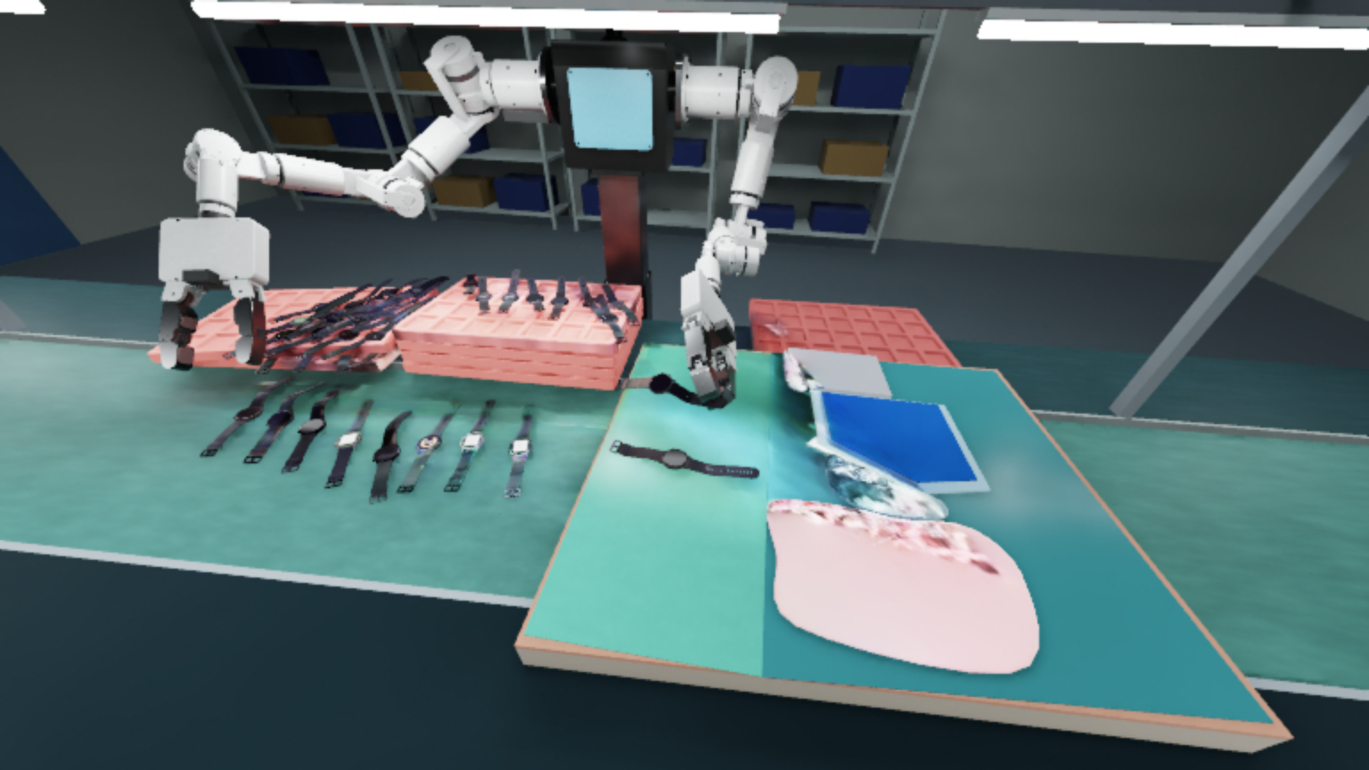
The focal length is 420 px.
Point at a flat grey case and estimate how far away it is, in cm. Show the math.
Location: (847, 375)
Opposite edges: (796, 367), (885, 377)
Apparent size = sqrt((885 - 796)^2 + (377 - 367)^2) = 90 px
True size: about 18.8 cm
Distance from the camera = focal length * true size / apparent size = 420 * 18.8 / 90 = 87.7 cm
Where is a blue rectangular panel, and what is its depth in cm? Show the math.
Location: (901, 441)
Opposite edges: (829, 432), (960, 447)
Apparent size = sqrt((960 - 829)^2 + (447 - 432)^2) = 132 px
True size: about 22.7 cm
Distance from the camera = focal length * true size / apparent size = 420 * 22.7 / 132 = 72.2 cm
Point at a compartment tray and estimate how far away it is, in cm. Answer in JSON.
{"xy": [524, 327], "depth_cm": 94.5}
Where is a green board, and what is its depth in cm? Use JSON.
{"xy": [696, 569], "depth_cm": 55.6}
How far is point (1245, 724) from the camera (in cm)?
43.7
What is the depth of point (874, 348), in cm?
108.7
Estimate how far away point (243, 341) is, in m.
0.81
